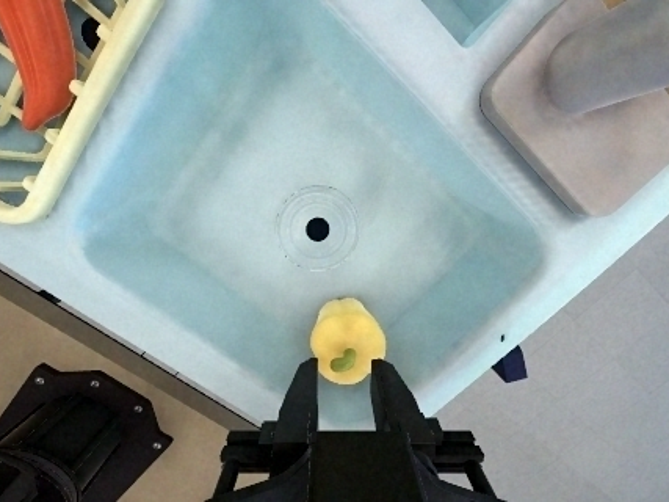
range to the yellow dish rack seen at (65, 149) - 10.9cm.
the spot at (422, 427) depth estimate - 9.9cm.
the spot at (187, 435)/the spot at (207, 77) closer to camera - The spot at (207, 77).
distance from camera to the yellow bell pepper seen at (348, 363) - 14.9cm.
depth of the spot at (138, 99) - 11.1cm.
